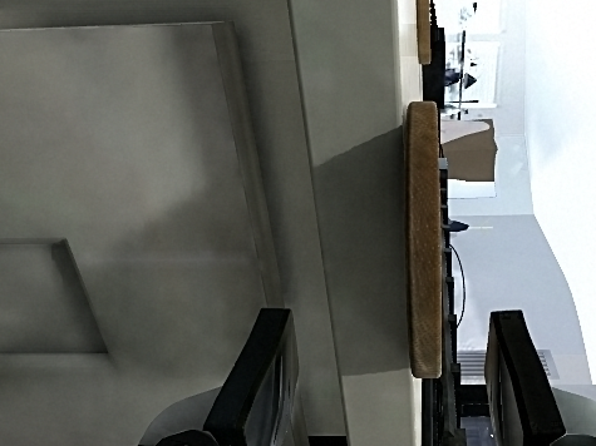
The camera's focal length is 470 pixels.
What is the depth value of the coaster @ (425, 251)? 12.2 centimetres
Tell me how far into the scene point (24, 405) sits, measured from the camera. 26.4 centimetres
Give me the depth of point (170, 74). 17.1 centimetres
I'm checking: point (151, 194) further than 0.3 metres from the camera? No
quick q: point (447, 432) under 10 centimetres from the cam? No
